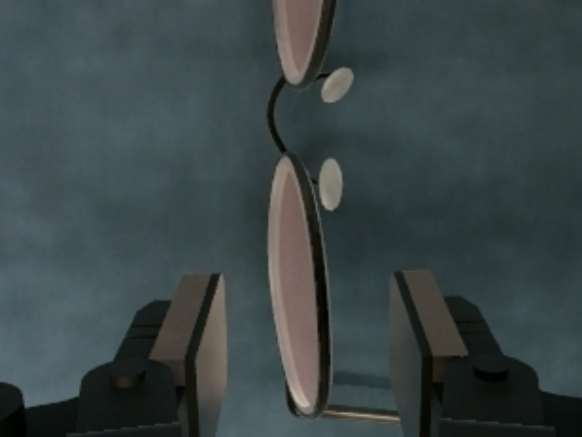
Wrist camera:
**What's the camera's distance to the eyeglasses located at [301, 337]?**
170 millimeters

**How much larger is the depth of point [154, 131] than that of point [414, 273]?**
45 millimeters

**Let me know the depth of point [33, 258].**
207 millimeters

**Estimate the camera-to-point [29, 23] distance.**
190 millimeters

